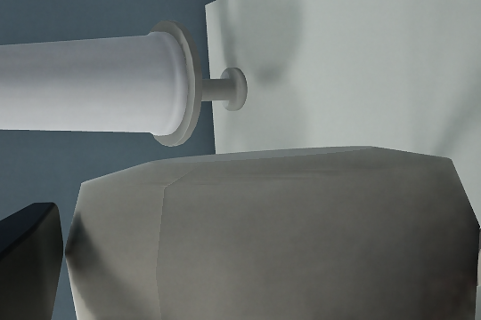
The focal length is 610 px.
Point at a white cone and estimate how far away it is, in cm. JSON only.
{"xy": [100, 76], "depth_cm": 32.4}
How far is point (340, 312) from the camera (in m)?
0.084
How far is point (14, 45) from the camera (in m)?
0.319
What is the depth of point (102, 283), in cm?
9.5
